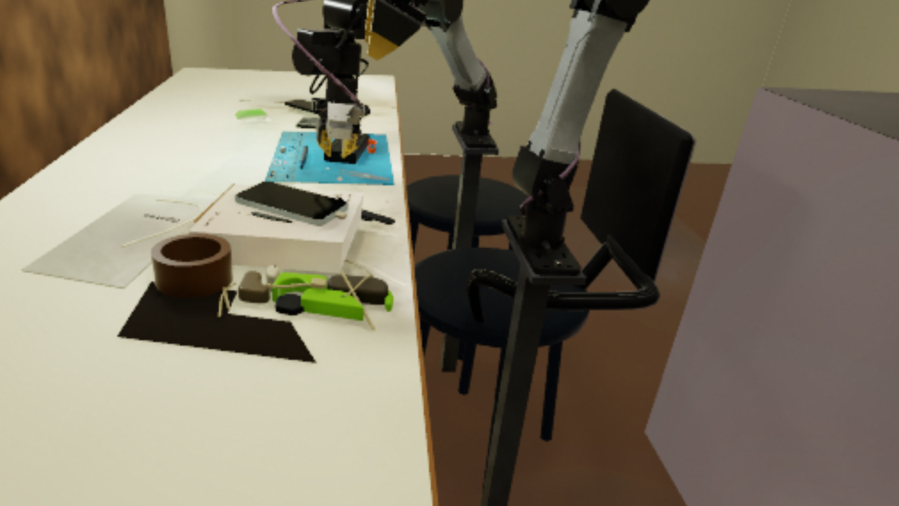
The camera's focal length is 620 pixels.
Query: What would you say the width of the brown tape roll near [177, 278] is in centimeters?
Result: roughly 9.5cm
Query: From the camera's point of view, is the brown tape roll near [177, 278] or the blue repair mat near [367, 164] farther away?
Result: the blue repair mat
Query: For this image, determine the depth of the flat black sheet near [175, 325]. Report lengths in centimeters.
Result: roughly 73.9cm
